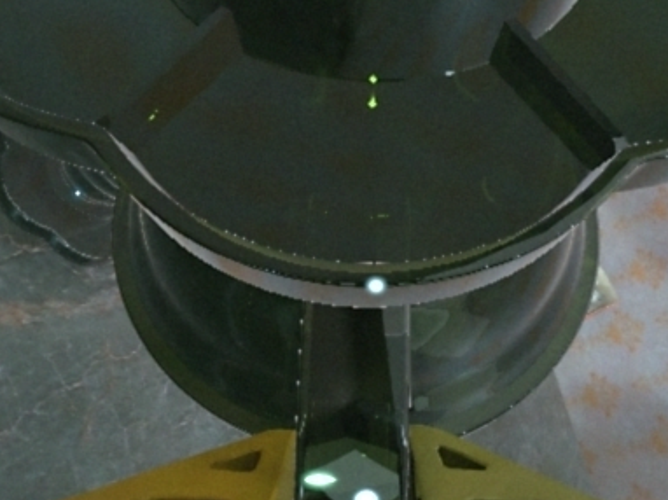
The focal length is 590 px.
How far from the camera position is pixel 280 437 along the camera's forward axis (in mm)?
85

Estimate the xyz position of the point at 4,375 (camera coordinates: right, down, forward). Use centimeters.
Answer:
(-13.5, 4.9, 25.7)

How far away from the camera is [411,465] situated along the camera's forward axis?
76mm

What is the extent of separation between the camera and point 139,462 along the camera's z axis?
0.292 metres

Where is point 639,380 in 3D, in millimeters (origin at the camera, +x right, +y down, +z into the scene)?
(416, 170, 810)

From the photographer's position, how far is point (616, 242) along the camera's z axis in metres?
0.852

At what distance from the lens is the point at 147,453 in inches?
11.68

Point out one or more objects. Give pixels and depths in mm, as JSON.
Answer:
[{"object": "dark green dripper", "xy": [581, 9], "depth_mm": 59}]

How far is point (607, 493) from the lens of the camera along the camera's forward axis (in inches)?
32.05

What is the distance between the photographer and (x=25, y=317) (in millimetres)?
271

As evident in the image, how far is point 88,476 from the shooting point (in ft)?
0.889
